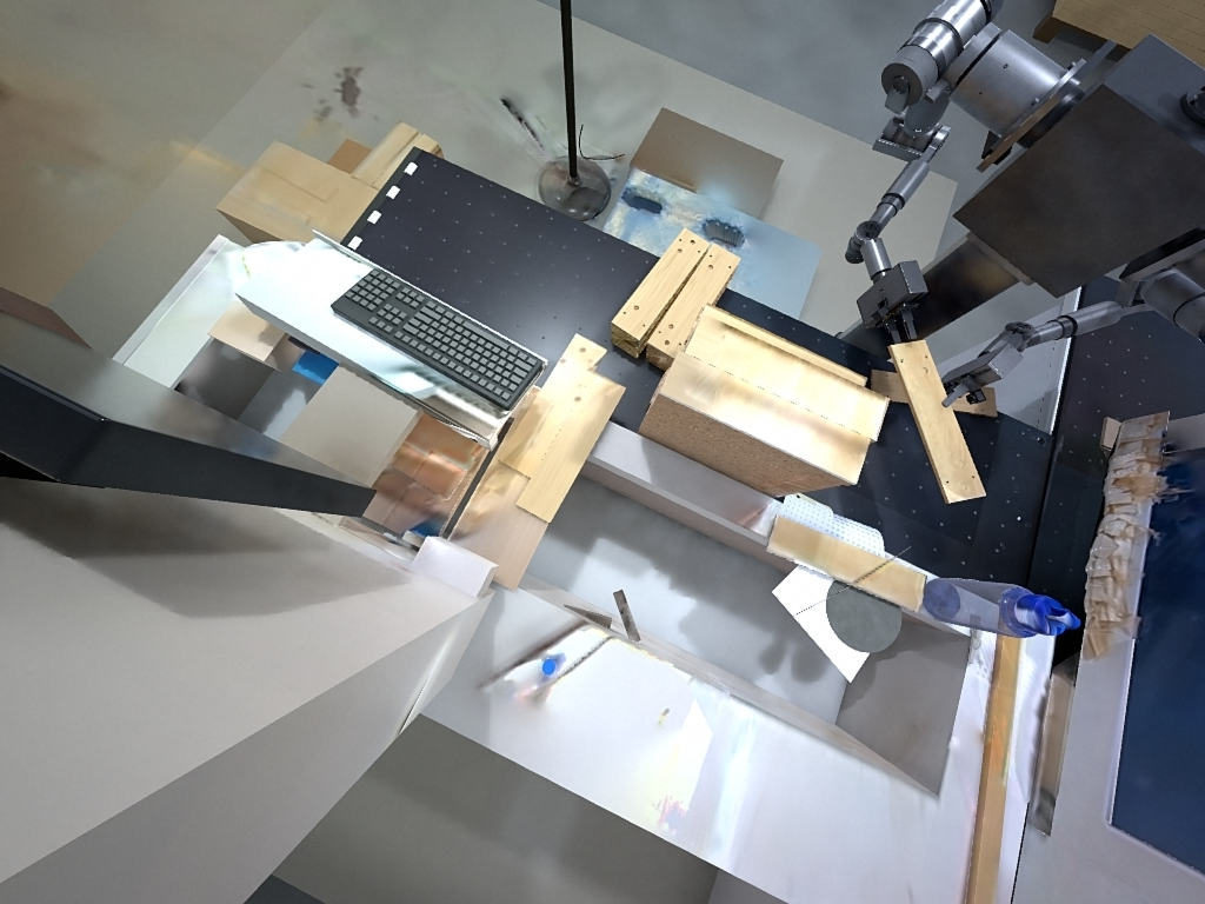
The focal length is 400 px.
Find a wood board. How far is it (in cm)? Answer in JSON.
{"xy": [944, 441], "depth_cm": 91.1}
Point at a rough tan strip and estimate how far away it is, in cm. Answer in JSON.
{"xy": [1129, 486], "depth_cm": 95.2}
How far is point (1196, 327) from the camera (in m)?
0.787
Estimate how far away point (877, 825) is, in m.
0.850
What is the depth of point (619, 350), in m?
1.174
